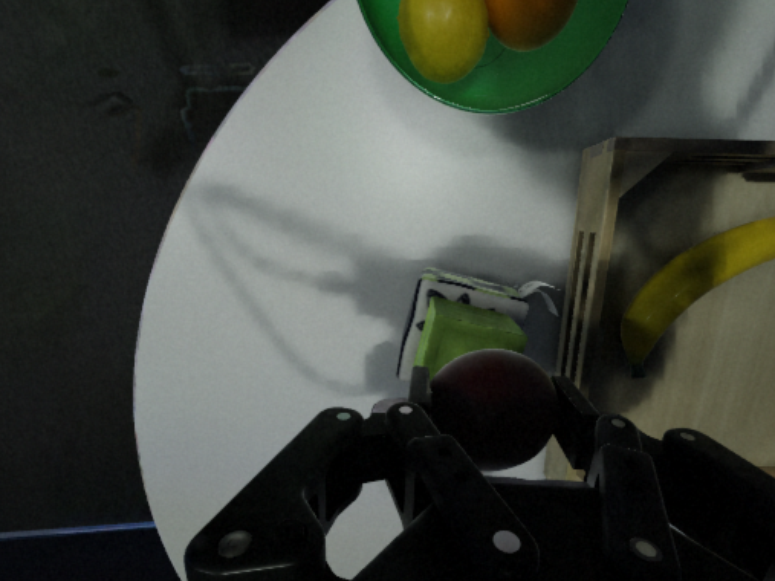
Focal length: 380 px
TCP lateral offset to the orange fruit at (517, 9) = right 28 mm
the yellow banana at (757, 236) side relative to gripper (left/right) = right
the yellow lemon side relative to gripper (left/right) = left
